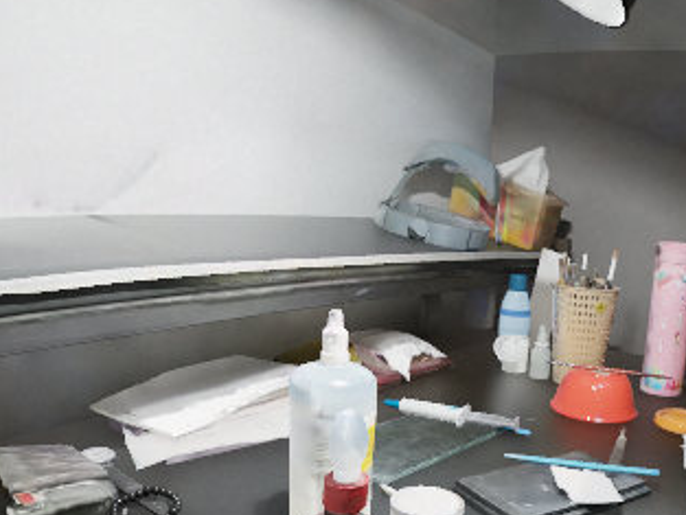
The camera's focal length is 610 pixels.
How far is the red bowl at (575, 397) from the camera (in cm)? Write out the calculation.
Physical span ~ 9.7 cm
Edge pixels: (556, 391), (633, 401)
Apparent span = sqrt((633 - 556)**2 + (401 - 391)**2) = 78 px
Distance from the camera = focal length * physical span / apparent span = 610 * 9.7 / 78 = 75.9 cm
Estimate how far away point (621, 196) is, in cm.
118.3
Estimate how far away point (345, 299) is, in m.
0.638
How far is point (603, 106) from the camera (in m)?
1.172
